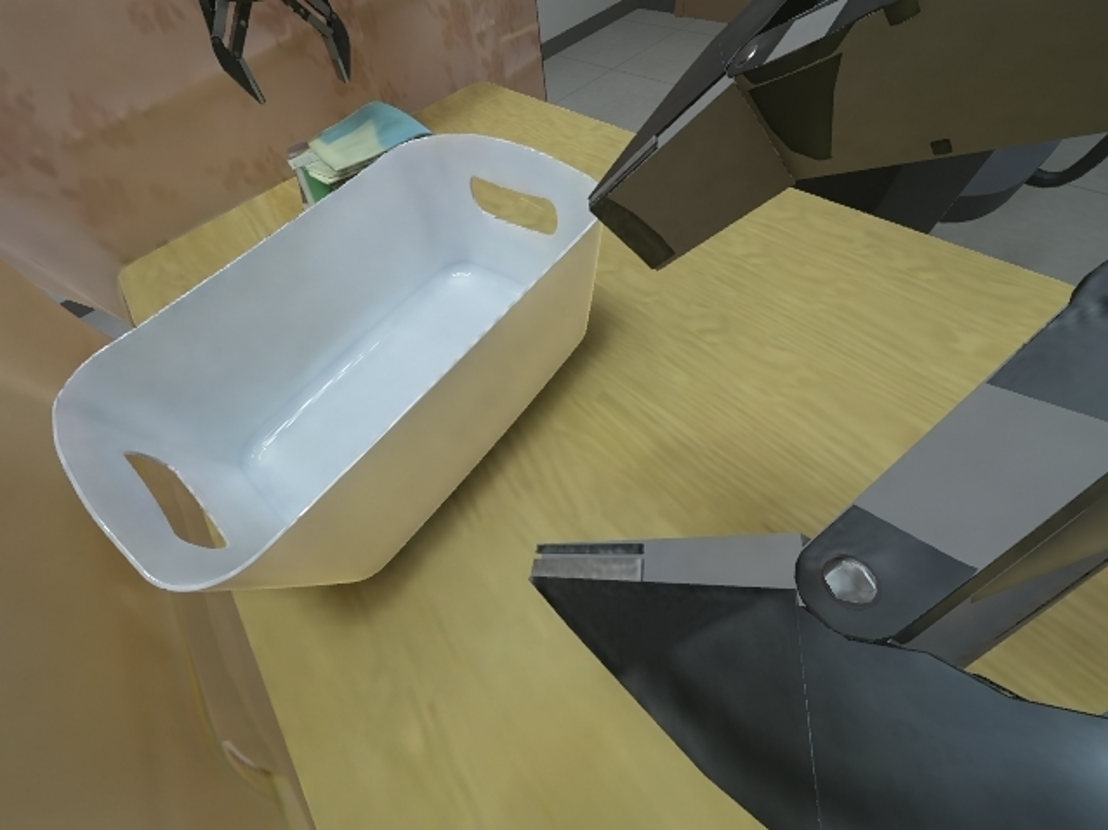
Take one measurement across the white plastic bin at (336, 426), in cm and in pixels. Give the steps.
Actual span ≈ 22.5 cm
Opposite edges: (267, 238), (446, 498)
Apparent span = √((446 − 267)² + (498 − 238)²) = 316 px
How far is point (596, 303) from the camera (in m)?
0.353
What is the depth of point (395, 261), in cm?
35.0
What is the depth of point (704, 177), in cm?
8.8
